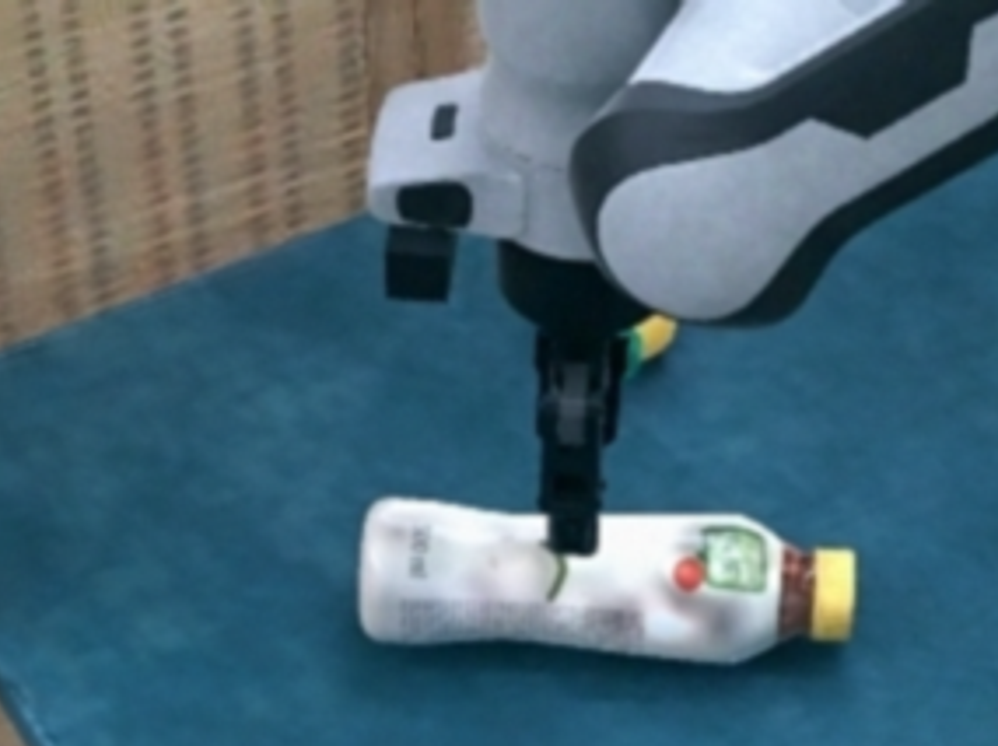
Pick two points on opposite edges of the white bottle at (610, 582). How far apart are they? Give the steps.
Real size ≈ 20.4 cm
Edges: (361, 570), (815, 593)
Size in pixels = √((815 - 361)² + (593 - 570)²) = 455 px
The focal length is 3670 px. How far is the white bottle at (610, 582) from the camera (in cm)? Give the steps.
Depth = focal length · real size / size in pixels = 3670 · 20.4 / 455 = 164.5 cm
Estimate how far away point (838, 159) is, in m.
1.268
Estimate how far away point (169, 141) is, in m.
2.186
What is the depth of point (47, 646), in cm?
167.7
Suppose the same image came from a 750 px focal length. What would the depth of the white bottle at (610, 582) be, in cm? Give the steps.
Depth = focal length · real size / size in pixels = 750 · 20.4 / 455 = 33.6 cm
